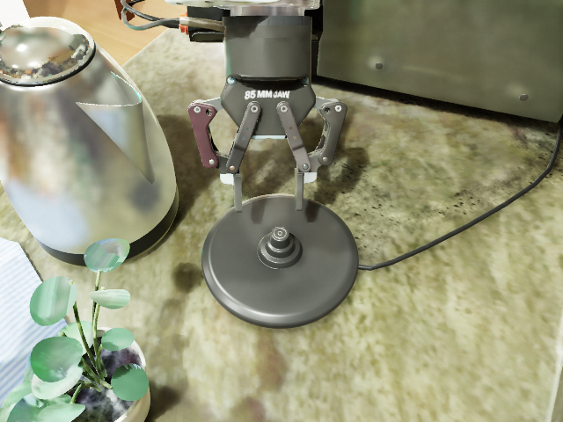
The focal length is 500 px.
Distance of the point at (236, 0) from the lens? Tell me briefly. The camera is 353 millimeters from the point at (236, 0).
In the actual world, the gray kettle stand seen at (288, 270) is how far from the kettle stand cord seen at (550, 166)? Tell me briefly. Around 348 millimeters.
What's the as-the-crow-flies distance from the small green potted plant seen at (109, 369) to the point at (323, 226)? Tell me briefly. Approximately 250 millimeters.
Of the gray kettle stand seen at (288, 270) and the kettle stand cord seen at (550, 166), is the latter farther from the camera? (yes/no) Yes.
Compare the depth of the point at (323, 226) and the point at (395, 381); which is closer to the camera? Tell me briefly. The point at (395, 381), I think.
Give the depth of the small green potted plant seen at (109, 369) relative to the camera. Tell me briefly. The depth is 388 millimeters.
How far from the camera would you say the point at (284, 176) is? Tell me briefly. It's about 592 millimeters away.
